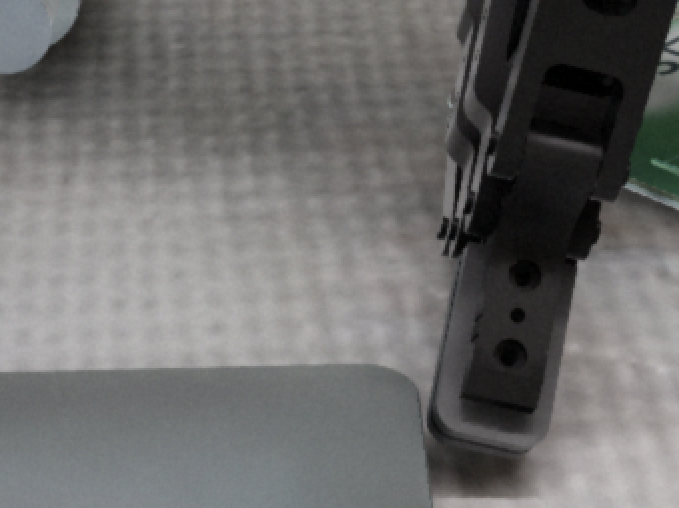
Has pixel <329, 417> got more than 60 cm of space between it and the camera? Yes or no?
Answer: No
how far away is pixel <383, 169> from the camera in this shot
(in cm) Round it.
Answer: 46 cm
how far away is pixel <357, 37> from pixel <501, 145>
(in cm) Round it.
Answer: 20 cm
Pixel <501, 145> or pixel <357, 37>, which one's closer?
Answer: Pixel <501, 145>
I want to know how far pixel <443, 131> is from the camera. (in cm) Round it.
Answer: 47 cm
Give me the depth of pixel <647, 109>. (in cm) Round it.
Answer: 48 cm
